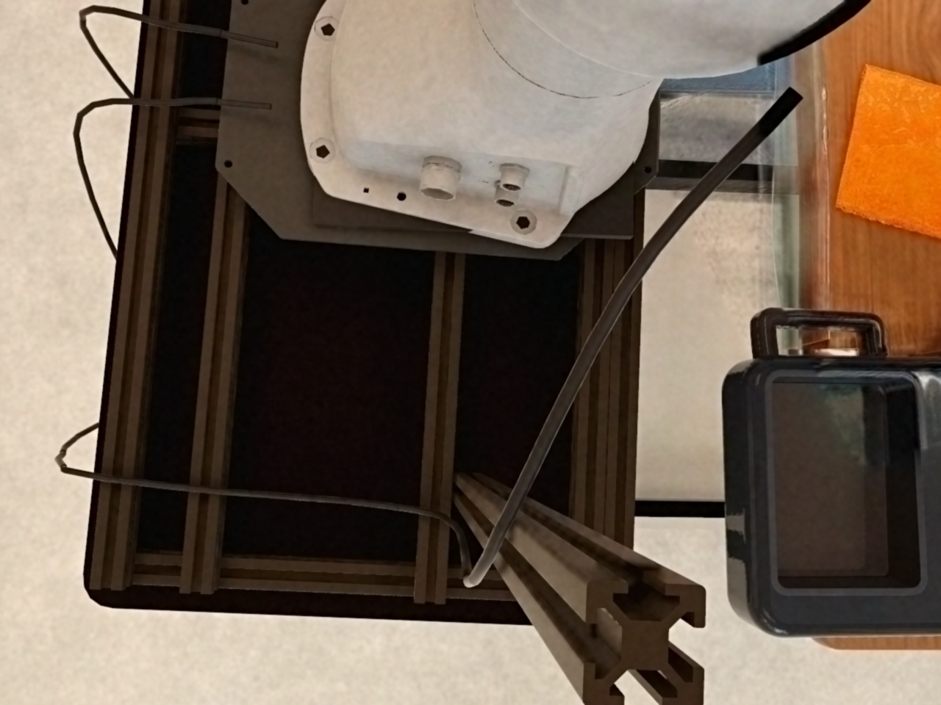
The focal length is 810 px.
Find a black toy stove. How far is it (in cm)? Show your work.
Location: (826, 507)
Edges: (831, 310), (831, 637)
Size in pixels = 637 - 310 = 327 px
Physical size ≈ 20.0 cm
Depth = focal length * physical size / size in pixels = 810 * 20.0 / 327 = 49.5 cm
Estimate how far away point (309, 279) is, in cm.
56.8
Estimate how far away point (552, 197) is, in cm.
49.4
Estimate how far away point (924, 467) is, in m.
0.501
